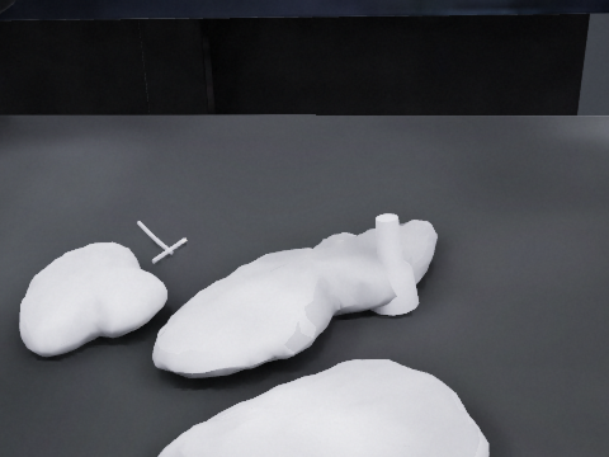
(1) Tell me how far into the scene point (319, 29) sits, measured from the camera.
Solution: Somewhere near 64.4cm.
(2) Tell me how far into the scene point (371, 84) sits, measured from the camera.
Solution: Approximately 66.0cm.
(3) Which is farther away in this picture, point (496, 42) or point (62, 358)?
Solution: It would be point (496, 42).
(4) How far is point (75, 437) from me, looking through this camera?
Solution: Maybe 17.5cm.
